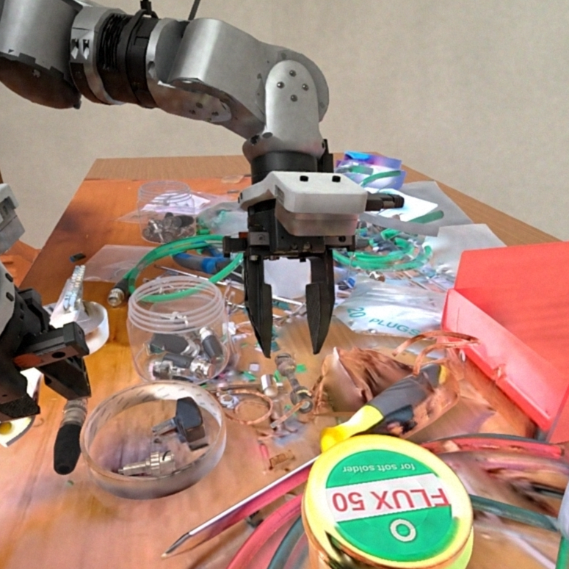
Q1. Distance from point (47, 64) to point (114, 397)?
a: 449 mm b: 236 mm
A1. b

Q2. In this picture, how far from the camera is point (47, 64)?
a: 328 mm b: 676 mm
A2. a

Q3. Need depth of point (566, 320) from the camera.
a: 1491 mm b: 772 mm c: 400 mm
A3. c

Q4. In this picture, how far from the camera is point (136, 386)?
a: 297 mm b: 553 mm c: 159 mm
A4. a

